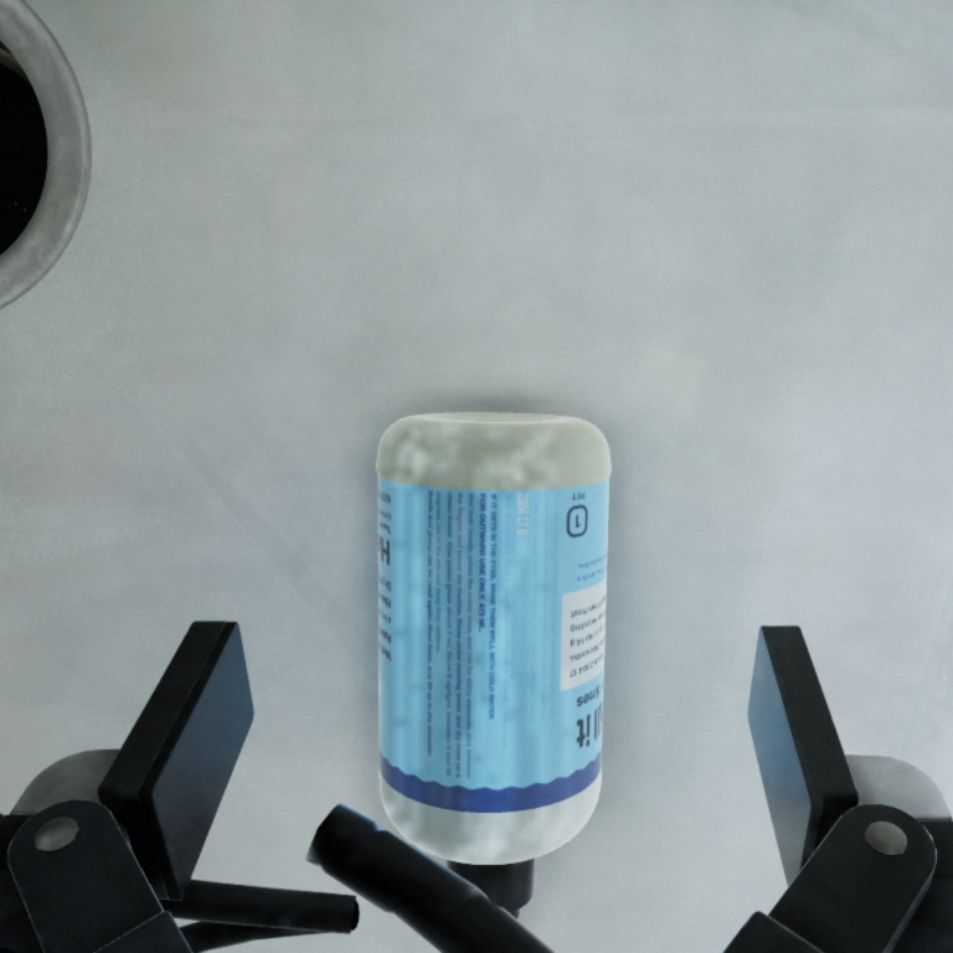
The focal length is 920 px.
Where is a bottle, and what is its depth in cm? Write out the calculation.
Location: (458, 733)
Endpoints: (493, 413), (493, 864)
Size in the image = 864 − 413 = 451 px
Physical size ≈ 12.1 cm
Distance = focal length × physical size ÷ size in the image = 920 × 12.1 ÷ 451 = 24.7 cm
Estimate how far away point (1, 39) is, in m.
0.275
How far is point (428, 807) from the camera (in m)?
0.246
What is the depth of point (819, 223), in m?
0.291
